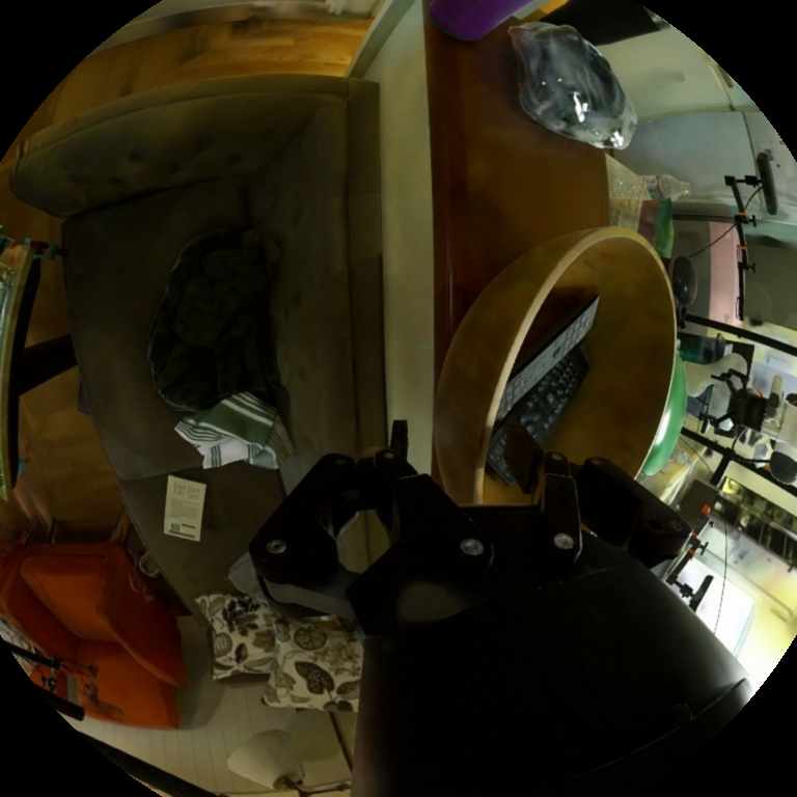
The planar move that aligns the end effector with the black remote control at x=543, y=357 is 88 mm to the right and 27 mm up.
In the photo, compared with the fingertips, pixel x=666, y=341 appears higher.
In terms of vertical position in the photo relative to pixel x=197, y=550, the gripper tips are further up.
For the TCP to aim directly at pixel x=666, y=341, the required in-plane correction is 239 mm to the right and 51 mm up.
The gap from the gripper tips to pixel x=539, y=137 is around 336 mm.
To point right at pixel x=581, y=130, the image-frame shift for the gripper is up.
